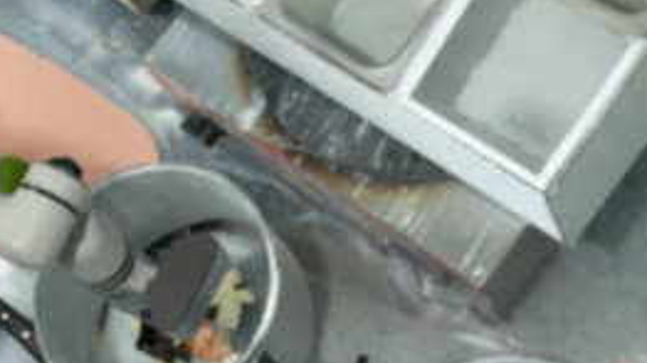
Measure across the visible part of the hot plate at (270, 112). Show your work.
Physical size ≈ 45.1 cm
Edges: (149, 51), (523, 287)
Size in the image = √((523 − 149)² + (287 − 51)²) = 442 px
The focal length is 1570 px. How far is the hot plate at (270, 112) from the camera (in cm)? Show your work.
Depth = focal length × physical size ÷ size in the image = 1570 × 45.1 ÷ 442 = 160.2 cm
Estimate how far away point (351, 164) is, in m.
1.510
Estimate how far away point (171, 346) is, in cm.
157.1
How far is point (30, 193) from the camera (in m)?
1.318
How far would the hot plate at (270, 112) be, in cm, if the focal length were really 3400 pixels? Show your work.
Depth = focal length × physical size ÷ size in the image = 3400 × 45.1 ÷ 442 = 346.9 cm
